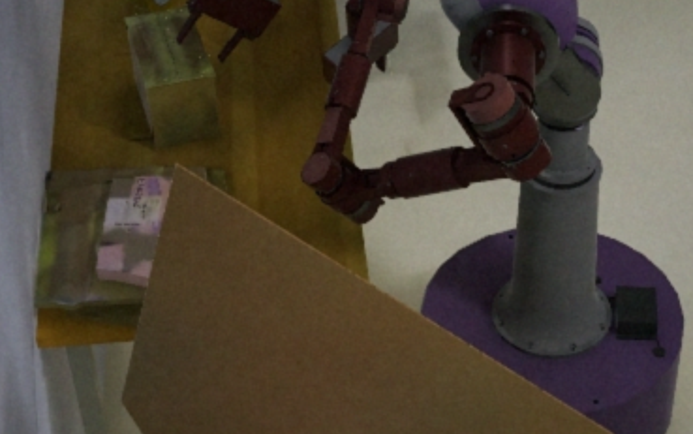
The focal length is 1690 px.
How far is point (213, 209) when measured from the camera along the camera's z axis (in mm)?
2757

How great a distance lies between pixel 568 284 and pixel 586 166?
0.275 meters

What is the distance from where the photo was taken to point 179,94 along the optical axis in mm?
3299

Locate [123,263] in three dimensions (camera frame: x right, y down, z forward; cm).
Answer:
(-39.9, 8.4, 300.9)

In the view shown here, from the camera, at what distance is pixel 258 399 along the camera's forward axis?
2.952 meters

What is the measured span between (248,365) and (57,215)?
51.1 centimetres

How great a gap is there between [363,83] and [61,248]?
2.065ft

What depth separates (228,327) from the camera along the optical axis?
2.874 metres

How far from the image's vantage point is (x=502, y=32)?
9.426 ft

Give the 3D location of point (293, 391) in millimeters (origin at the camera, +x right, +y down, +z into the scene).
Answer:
(-92, 306, 2946)

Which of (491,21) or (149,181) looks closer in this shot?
(491,21)

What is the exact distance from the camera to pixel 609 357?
11.427 ft

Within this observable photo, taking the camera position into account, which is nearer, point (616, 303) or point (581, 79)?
point (581, 79)

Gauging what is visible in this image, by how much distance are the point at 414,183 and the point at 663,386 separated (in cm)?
89.9

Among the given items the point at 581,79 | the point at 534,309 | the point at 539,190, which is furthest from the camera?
the point at 534,309

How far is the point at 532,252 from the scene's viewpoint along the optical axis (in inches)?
132.76

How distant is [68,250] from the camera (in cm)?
307.9
